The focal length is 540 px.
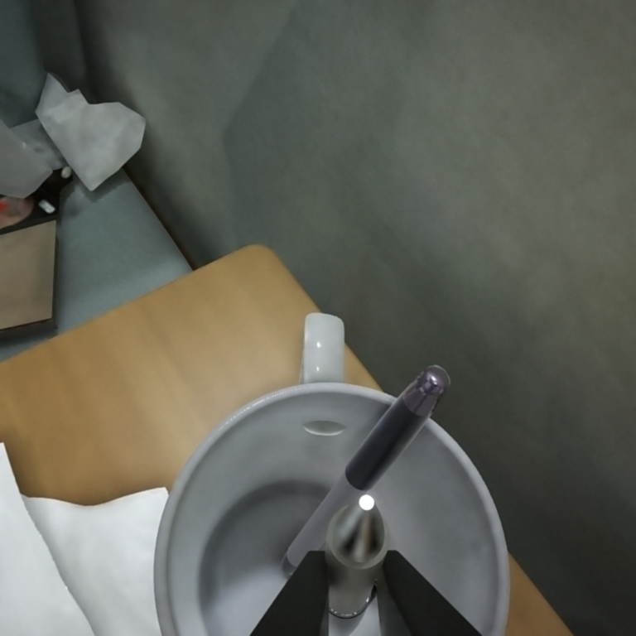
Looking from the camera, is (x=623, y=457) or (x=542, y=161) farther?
(x=623, y=457)

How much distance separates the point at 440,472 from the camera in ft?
0.538

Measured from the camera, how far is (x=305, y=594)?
91 millimetres

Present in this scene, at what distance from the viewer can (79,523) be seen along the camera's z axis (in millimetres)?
229

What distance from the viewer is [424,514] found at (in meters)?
0.187

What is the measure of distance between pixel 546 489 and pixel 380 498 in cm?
20.7

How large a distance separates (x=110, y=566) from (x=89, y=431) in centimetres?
6.7

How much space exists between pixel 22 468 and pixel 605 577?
0.360 metres

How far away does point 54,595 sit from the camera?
0.215 meters

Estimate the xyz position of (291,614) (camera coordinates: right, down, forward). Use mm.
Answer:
(-4, 46, 85)

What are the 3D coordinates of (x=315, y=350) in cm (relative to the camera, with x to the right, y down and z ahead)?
(-0.1, 1.1, 17.7)

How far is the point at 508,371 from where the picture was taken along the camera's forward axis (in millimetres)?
353

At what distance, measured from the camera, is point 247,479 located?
21.9 cm

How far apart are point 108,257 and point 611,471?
1.820 feet

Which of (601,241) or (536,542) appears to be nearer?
(601,241)

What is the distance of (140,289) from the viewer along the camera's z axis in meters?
0.628

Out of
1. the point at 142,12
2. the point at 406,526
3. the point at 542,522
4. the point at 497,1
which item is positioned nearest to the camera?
the point at 406,526

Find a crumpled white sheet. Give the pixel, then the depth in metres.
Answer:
(74, 122), 0.679 metres
